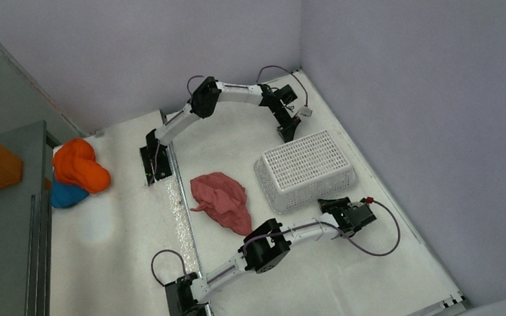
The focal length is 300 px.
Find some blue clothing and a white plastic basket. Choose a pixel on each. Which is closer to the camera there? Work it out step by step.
Blue clothing: pixel (65, 193), depth ~ 122.1 cm
White plastic basket: pixel (277, 209), depth ~ 110.8 cm
Depths: 110.8 < 122.1
Closer: white plastic basket
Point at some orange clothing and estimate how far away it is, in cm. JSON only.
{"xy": [73, 168], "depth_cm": 120.9}
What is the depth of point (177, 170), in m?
1.293
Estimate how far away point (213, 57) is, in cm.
133.4
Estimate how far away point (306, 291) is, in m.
0.964
